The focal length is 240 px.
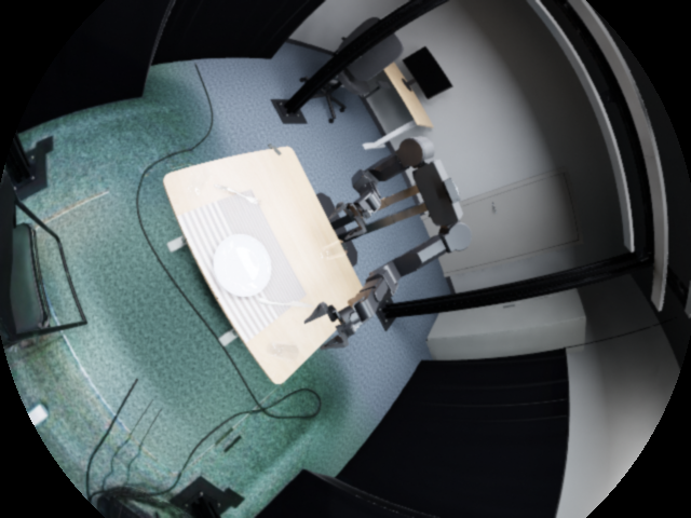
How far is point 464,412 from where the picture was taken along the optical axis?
64.54 inches

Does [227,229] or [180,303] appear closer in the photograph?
[227,229]

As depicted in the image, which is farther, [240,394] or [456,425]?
[456,425]

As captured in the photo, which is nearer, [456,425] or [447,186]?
[447,186]

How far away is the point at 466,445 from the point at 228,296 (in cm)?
192.6

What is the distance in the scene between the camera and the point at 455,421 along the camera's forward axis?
5.241ft

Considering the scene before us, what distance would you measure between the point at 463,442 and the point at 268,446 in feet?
4.715

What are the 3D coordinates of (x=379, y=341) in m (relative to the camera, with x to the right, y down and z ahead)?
(0.328, 0.797, 2.245)

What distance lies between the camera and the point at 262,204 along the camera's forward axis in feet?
2.792

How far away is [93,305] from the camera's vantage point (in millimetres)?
749

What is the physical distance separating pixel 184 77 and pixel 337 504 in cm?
327.9

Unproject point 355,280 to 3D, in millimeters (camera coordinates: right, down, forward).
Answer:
(47, 97, 1119)

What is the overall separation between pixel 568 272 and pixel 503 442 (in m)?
1.325

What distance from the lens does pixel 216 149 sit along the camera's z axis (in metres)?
1.460

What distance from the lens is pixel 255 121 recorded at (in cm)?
175.1

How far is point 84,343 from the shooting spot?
2.170 feet

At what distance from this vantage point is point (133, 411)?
747 millimetres
